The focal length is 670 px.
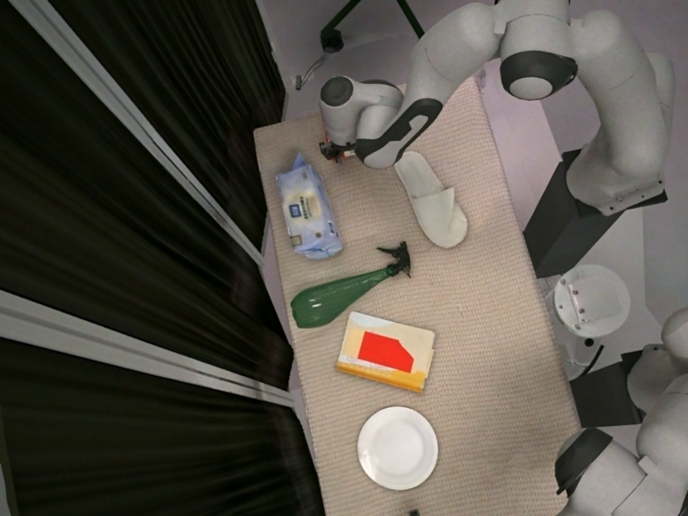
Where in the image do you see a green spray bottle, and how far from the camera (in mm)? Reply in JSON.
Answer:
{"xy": [320, 308], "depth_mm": 1521}

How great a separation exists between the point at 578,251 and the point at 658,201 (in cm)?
43.6

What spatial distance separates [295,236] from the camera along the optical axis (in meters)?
1.56

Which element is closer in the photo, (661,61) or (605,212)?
(661,61)

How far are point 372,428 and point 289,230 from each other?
1.622 feet

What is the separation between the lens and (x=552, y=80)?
1.06 m

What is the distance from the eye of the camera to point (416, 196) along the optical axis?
1655mm

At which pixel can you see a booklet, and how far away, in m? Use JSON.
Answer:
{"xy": [419, 338], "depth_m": 1.558}

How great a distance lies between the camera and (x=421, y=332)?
1.56 m

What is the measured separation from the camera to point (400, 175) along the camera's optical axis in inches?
65.89

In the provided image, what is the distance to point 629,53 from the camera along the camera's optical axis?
1083 millimetres

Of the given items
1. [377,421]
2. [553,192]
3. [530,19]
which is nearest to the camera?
[530,19]

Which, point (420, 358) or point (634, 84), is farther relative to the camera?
point (420, 358)

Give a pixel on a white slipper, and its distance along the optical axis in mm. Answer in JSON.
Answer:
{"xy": [447, 214], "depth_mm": 1619}

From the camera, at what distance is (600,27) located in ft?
3.48

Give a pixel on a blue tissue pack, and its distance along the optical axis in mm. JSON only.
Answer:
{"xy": [299, 184], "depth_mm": 1591}

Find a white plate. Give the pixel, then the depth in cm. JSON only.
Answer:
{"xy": [398, 457], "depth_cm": 149.8}

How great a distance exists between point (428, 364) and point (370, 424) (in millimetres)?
191

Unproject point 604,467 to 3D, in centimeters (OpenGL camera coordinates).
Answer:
(38.0, -30.7, -97.4)

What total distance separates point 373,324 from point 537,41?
2.509 ft

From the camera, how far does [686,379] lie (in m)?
1.05

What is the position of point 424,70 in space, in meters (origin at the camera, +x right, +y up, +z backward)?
(0.144, 0.332, -1.184)
